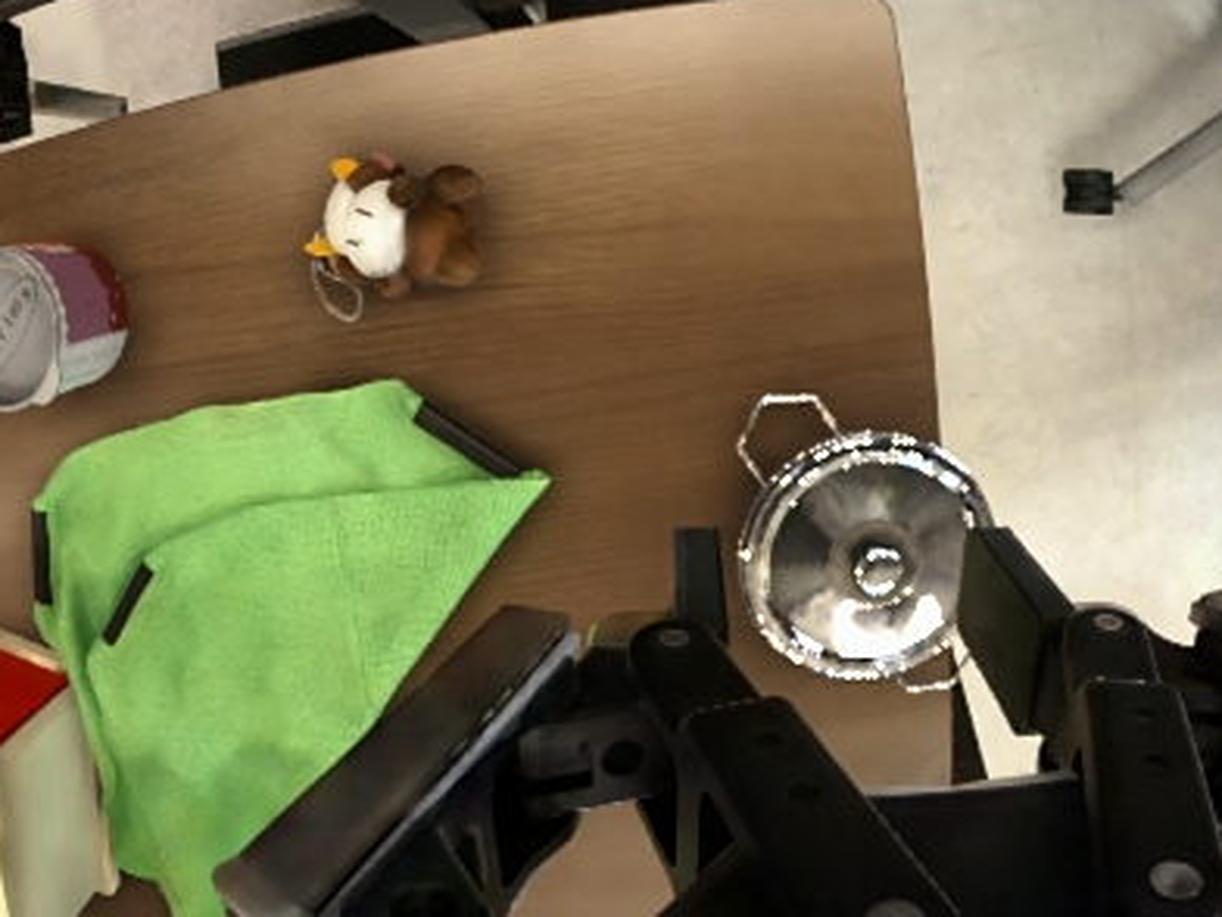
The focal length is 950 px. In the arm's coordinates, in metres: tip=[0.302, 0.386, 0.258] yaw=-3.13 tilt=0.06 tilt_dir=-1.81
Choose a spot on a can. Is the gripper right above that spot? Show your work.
Can: at (73, 291)
Going straight down, the gripper lands at: (740, 372)
Gap right in the image ~ -0.262 m
Gap up in the image ~ 0.035 m
Image right, in the arm's axes = (cos(yaw), sin(yaw)) = (cos(-3.13), sin(-3.13)) = (-1.000, -0.012)
Image up, in the arm's axes = (-sin(yaw), cos(yaw)) = (0.012, -1.000)
Move = gap right * image right + gap up * image up = -0.262 * (-1.000, -0.012) + 0.035 * (0.012, -1.000) = (0.262, -0.032) m
Goal = tip + move = (0.302, 0.386) + (0.262, -0.032) = (0.564, 0.354) m
Distance to move = sqrt(0.262**2 + (-0.032)**2) = 0.264 m
Lined up (within 0.02 m)? 0.264 >= 0.02, so no
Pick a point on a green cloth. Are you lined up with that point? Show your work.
Green cloth: at (241, 562)
Going straight down, the gripper lands at: (740, 372)
Gap right in the image ~ -0.211 m
Gap up in the image ~ -0.086 m
Image right, in the arm's axes = (cos(yaw), sin(yaw)) = (cos(-3.13), sin(-3.13)) = (-1.000, -0.012)
Image up, in the arm's axes = (-sin(yaw), cos(yaw)) = (0.012, -1.000)
Move = gap right * image right + gap up * image up = -0.211 * (-1.000, -0.012) + (-0.086) * (0.012, -1.000) = (0.210, 0.089) m
Goal = tip + move = (0.302, 0.386) + (0.210, 0.089) = (0.512, 0.475) m
Distance to move = sqrt(0.210**2 + 0.089**2) = 0.228 m
Lined up (within 0.02 m)? 0.228 >= 0.02, so no
